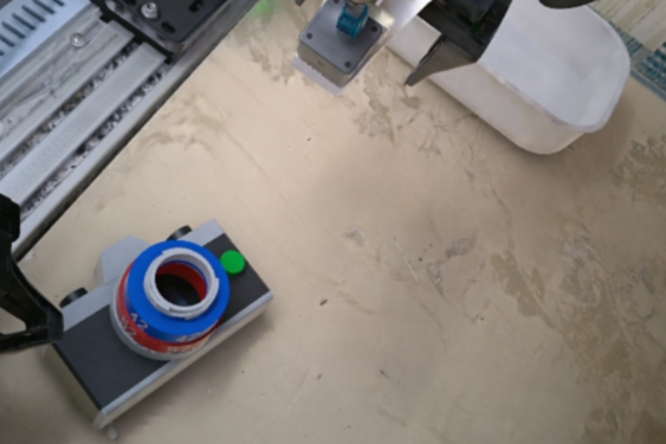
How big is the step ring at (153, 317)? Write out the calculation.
Physical span ≈ 6.1 cm
Edge pixels: (153, 337), (199, 245)
Span in pixels = sqrt((199 - 153)^2 + (337 - 245)^2) = 103 px
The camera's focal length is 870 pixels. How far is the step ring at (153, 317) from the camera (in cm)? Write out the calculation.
Distance from the camera = focal length * physical span / span in pixels = 870 * 6.1 / 103 = 51.5 cm
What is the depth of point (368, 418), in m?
0.591
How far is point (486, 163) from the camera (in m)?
0.764
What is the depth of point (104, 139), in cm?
62.4
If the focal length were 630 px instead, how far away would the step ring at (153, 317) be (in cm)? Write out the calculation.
Distance from the camera = focal length * physical span / span in pixels = 630 * 6.1 / 103 = 37.3 cm
